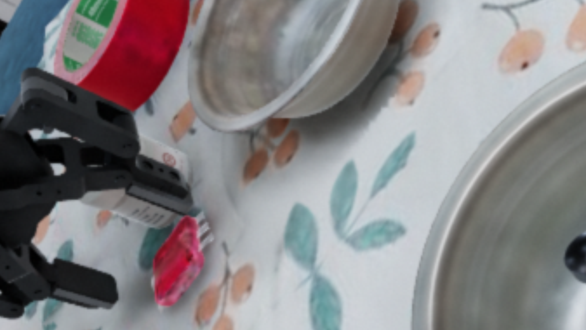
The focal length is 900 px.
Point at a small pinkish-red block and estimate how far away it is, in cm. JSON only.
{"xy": [173, 280], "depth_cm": 48.3}
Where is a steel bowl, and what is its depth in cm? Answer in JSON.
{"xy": [258, 61], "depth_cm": 47.5}
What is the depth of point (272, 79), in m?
0.471
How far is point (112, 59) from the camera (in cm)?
57.7
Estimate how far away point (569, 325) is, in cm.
28.7
